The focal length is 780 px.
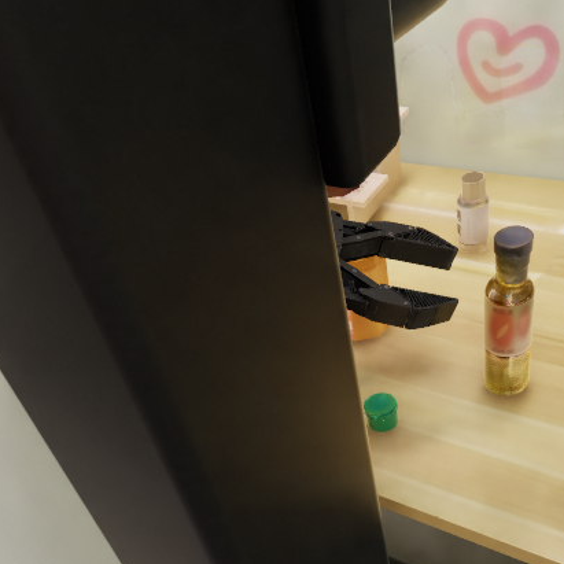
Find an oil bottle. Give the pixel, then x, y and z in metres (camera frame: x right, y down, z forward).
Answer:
(508,349), at (0.218, 0.069, 0.778)

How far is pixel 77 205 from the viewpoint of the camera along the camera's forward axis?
311 millimetres

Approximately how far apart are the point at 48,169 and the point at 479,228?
0.761 metres

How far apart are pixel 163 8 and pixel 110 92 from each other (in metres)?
0.043

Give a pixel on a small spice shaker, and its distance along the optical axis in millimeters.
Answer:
(475,242), 1001 millimeters

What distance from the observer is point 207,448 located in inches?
16.39

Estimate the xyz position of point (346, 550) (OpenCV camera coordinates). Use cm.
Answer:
(5.3, 21.9, 61.1)

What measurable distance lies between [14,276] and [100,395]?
0.251ft

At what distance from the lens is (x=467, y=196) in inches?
38.26

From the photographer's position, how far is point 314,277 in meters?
0.475

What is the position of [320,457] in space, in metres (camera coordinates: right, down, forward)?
(0.027, 0.123, 0.534)

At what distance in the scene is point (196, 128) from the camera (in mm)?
360

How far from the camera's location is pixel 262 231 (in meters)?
0.419

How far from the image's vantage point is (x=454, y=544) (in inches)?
59.29

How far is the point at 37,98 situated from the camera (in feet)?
0.941
